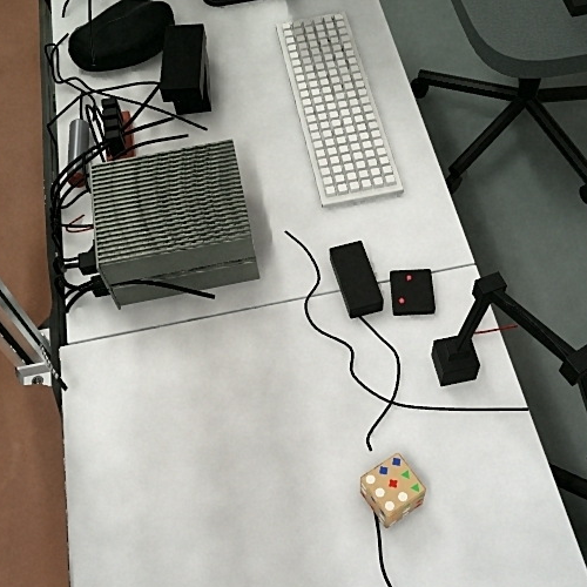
### what depth is the spot at (519,179) at
(A) 523 centimetres
(B) 214 centimetres
(C) 819 centimetres
(D) 334 centimetres
B

### How much extra depth does the keyboard at pixel (316,45) have over the control box at pixel (169,225)?
(A) 17 centimetres
(B) 30 centimetres
(C) 10 centimetres
(D) 51 centimetres
B

### How far is it from the keyboard at pixel (316,45) over to the control box at pixel (169,225)?
(A) 204 centimetres
(B) 50 centimetres
(C) 128 centimetres
(D) 80 centimetres
B

### Where along the depth axis is the spot at (285,309), counting from the camera?
(A) 28 centimetres
(B) 113 centimetres
(C) 225 centimetres
(D) 56 centimetres
B

